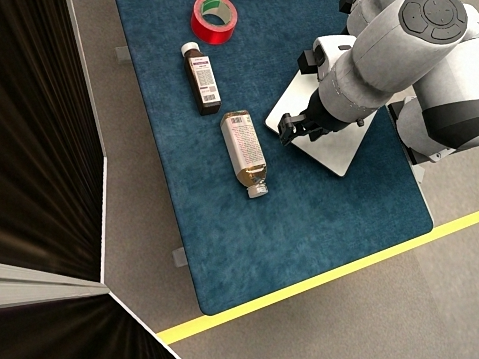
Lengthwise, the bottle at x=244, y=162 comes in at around 16.0 centimetres.
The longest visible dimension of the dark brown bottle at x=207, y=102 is 15.0 centimetres.
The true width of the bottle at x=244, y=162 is 7.0 centimetres.
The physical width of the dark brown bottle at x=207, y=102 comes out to 5.9 centimetres.
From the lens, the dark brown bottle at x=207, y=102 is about 76.4 centimetres away.
